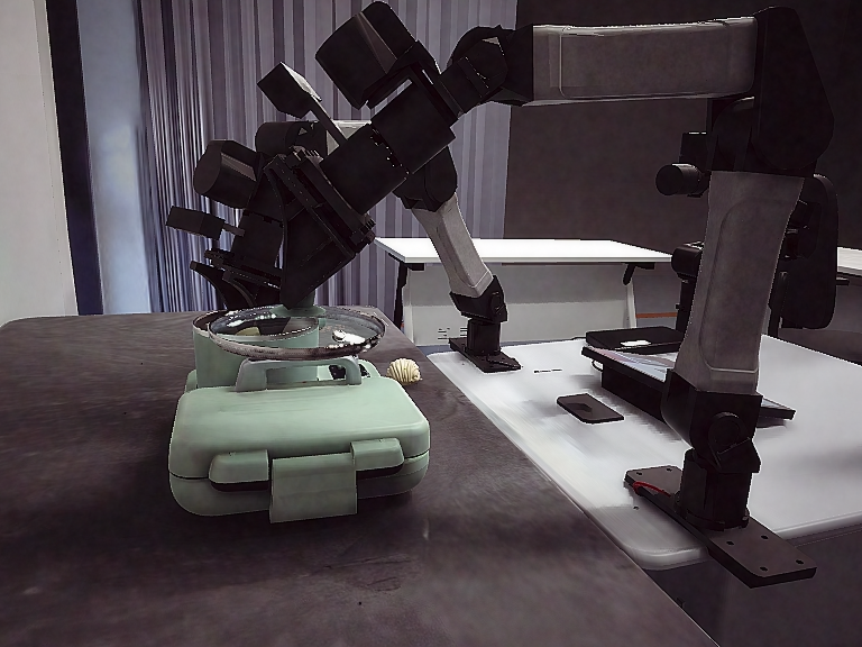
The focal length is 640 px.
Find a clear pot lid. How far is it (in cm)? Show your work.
Pixel: (306, 324)
Edges: (208, 325), (384, 325)
Apparent size = 384 - 208 = 176 px
Actual size ≈ 15.7 cm
Distance from the camera = focal length * actual size / apparent size = 640 * 15.7 / 176 = 57.1 cm
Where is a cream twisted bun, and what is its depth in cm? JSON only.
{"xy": [399, 368], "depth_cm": 101.9}
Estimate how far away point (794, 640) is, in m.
0.892
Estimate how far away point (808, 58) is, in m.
0.498
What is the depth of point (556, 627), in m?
0.500
